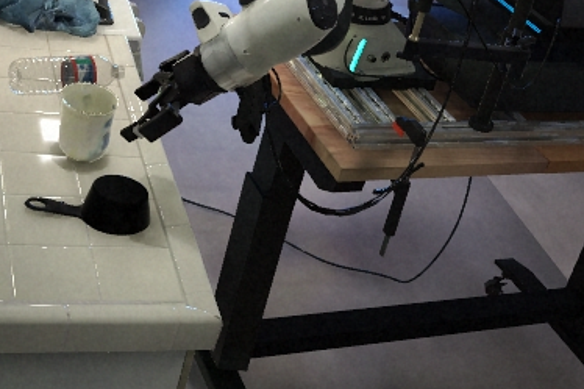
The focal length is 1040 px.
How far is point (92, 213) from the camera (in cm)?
143.1
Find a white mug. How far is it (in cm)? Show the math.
Location: (100, 107)
Endpoints: (84, 163), (90, 82)
Span in the image = sqrt((90 - 84)^2 + (163 - 82)^2) = 81 px
Physical span ≈ 12.5 cm
Distance from the camera = focal length * physical span / span in the image = 1040 * 12.5 / 81 = 160.5 cm
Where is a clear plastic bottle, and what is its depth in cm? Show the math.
Location: (46, 78)
Endpoints: (9, 77), (124, 72)
Span in the image = sqrt((124 - 9)^2 + (77 - 72)^2) = 115 px
Physical span ≈ 19.3 cm
Distance from the camera = focal length * physical span / span in the image = 1040 * 19.3 / 115 = 174.5 cm
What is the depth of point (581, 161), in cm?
204.8
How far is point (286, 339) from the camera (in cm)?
239.0
